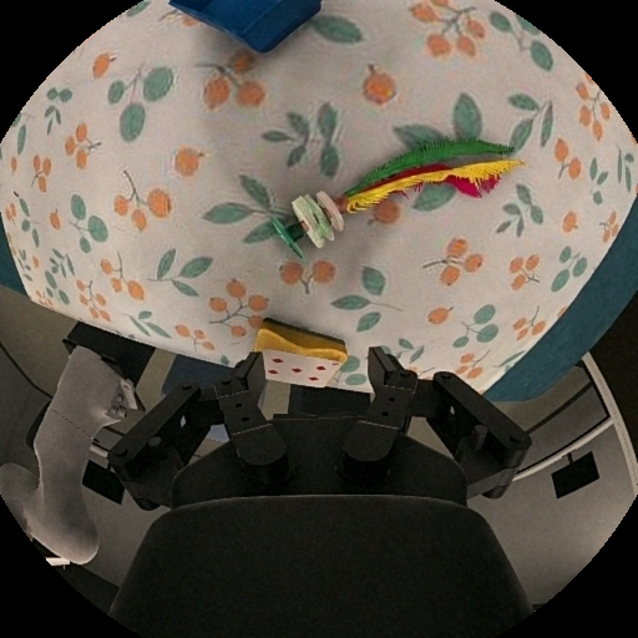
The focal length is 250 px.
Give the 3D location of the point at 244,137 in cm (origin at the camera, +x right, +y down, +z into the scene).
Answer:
(-5.3, -13.0, 14.2)

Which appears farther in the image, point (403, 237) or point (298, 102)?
point (403, 237)

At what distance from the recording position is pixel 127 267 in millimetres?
216

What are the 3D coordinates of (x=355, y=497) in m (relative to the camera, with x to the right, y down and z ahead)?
(0.005, 0.022, 0.026)

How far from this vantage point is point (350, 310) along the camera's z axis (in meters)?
0.250

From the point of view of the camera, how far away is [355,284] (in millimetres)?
228

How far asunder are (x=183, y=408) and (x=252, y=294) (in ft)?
0.539

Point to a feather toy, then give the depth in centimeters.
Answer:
(308,218), 14.9 centimeters

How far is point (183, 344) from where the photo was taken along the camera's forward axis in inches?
11.73

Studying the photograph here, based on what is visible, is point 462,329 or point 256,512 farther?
point 462,329

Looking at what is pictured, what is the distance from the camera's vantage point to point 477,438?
63 millimetres

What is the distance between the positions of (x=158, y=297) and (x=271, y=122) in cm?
21.6

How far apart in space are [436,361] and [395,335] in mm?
85

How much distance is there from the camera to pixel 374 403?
0.079 meters

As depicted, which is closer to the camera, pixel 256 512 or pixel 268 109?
pixel 256 512

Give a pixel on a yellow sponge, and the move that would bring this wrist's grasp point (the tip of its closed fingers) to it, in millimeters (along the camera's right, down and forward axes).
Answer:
[327,349], offset (10, 3, 104)

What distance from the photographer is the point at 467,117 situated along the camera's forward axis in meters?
0.118

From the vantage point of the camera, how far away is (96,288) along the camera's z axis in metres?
0.235

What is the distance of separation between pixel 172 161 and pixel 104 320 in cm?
27.1
